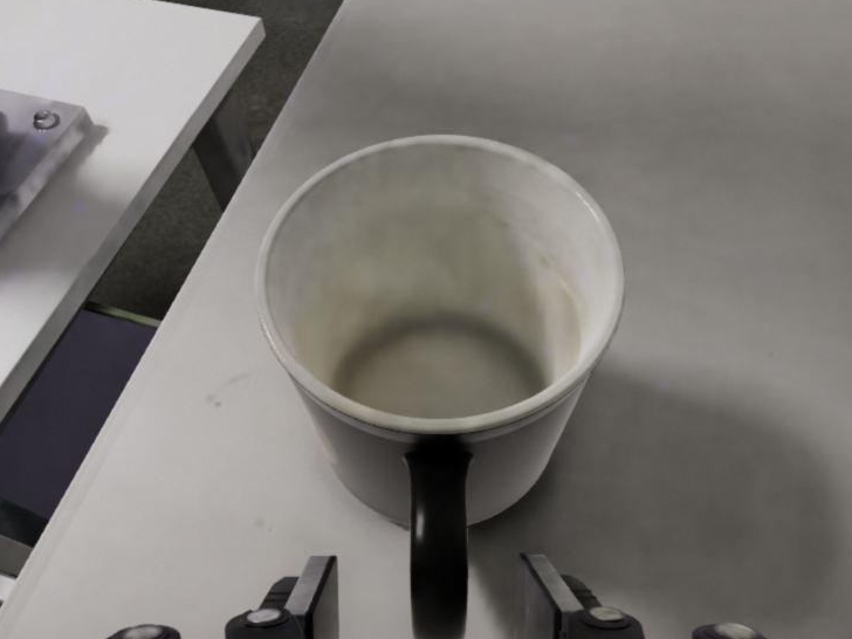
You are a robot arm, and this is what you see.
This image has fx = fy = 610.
end effector tip to the mug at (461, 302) distance - 11.7 cm
